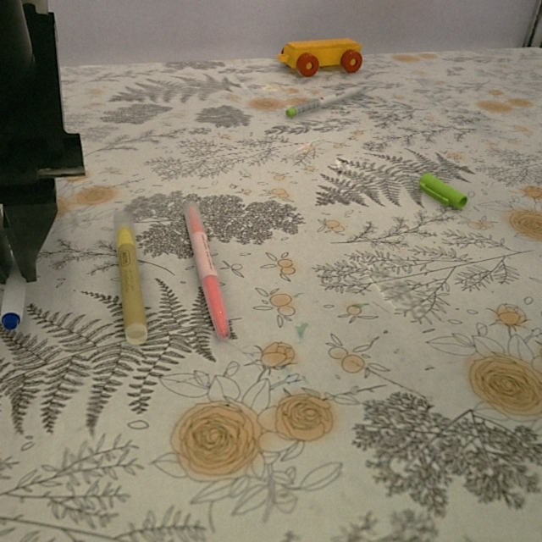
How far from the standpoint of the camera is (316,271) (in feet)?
1.072

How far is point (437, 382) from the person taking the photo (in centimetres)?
25.7

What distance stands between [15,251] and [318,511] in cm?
18.1

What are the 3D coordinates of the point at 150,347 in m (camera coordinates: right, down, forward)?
(-0.063, 0.040, 0.269)

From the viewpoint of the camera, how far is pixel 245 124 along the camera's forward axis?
1.709 feet

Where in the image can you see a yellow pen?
(135, 327)

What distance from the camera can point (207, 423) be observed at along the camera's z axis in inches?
9.16

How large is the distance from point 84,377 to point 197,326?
64 mm

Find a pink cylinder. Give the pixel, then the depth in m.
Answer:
(196, 225), 0.344 m

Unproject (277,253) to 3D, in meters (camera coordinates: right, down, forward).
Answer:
(0.004, -0.012, 0.341)

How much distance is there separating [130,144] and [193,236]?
0.183 m

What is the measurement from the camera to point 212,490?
0.207m

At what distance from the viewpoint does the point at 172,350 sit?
0.880 ft

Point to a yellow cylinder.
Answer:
(122,226)

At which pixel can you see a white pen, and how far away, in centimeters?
(330, 100), 56.7 centimeters

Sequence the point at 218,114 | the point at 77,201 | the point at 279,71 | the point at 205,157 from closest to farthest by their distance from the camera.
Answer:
the point at 77,201, the point at 205,157, the point at 218,114, the point at 279,71

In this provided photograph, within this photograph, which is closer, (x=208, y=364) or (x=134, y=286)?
(x=208, y=364)

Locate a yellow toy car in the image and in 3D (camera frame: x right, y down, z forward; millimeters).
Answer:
[333, 54], at (80, -280, 662)

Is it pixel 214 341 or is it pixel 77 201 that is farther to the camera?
pixel 77 201

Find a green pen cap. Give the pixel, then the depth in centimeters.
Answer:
(434, 188), 40.7 centimeters

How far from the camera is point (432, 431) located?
234mm

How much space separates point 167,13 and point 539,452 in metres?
0.678

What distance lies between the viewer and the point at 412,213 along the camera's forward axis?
389mm
